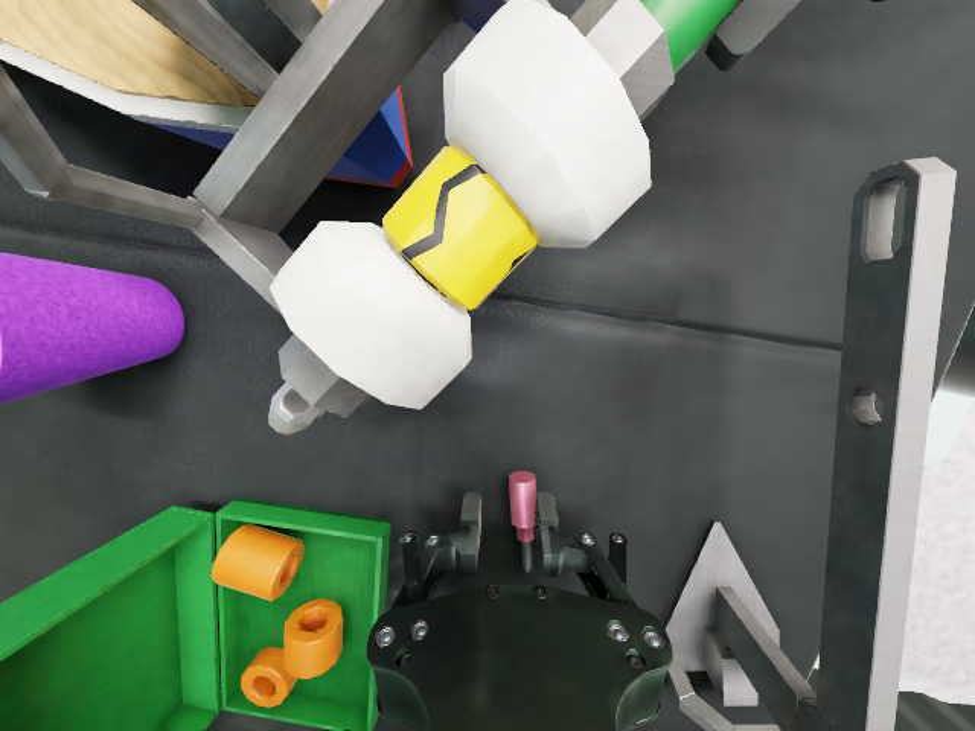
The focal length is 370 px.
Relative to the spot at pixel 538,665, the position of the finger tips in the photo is higher.
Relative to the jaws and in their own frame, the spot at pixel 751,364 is 5 inches right, 3 inches up and 1 inch forward.
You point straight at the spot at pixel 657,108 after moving 3 inches right and 7 inches up.
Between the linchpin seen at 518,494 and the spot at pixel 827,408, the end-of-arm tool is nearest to the linchpin seen at 518,494.
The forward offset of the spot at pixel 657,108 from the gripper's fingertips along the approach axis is 2 inches.
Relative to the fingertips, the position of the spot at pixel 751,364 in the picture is higher.
